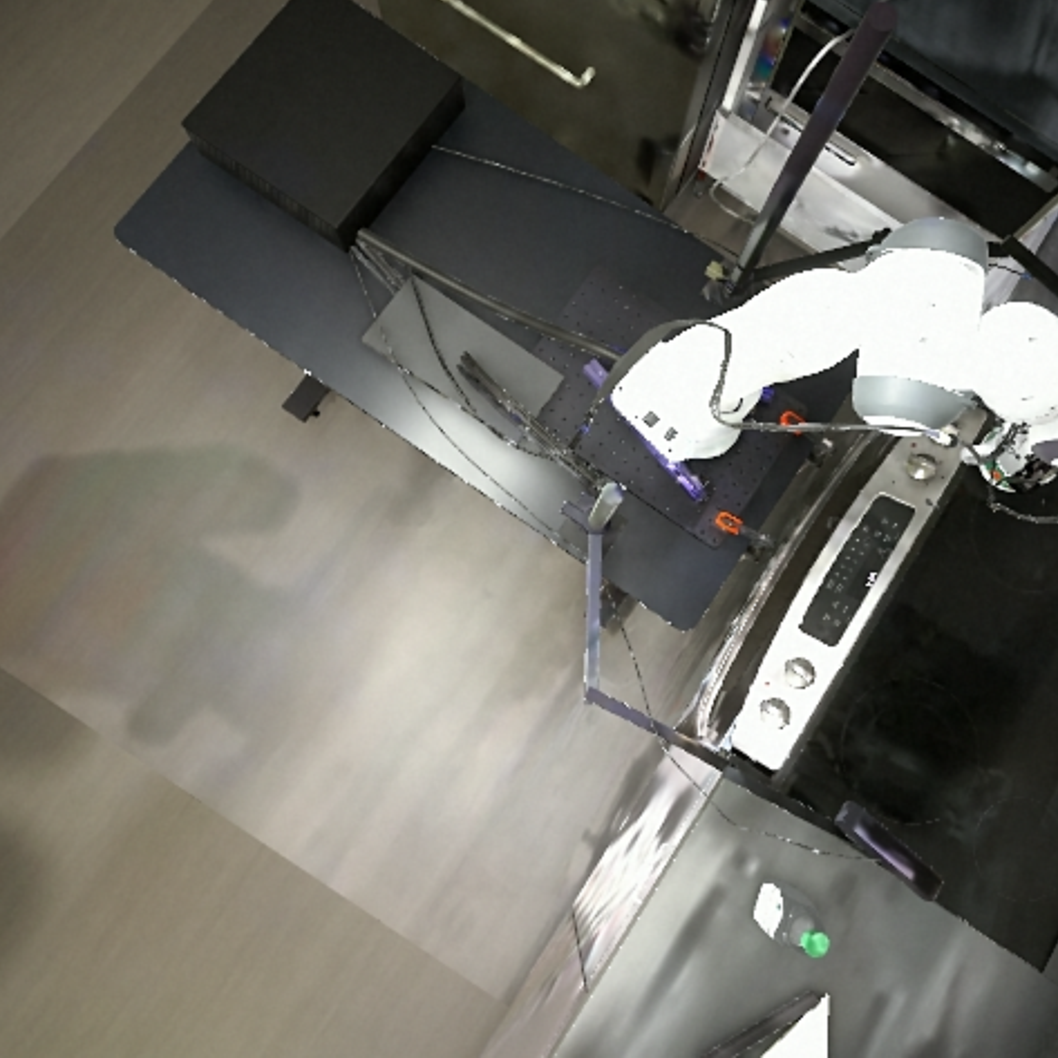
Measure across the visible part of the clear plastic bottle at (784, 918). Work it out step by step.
Physical size ≈ 7.8 cm
Edge pixels: (771, 937), (804, 894)
Size in pixels = √((804 - 771)² + (937 - 894)²) = 54 px
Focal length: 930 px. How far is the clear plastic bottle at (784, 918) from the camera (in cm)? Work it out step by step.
Distance = focal length · physical size / size in pixels = 930 · 7.8 / 54 = 134.3 cm
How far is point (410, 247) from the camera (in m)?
1.625
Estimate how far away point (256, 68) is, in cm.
154.5
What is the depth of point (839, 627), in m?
1.576
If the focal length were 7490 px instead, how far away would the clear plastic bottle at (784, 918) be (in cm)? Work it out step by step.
Distance = focal length · physical size / size in pixels = 7490 · 7.8 / 54 = 1081.9 cm
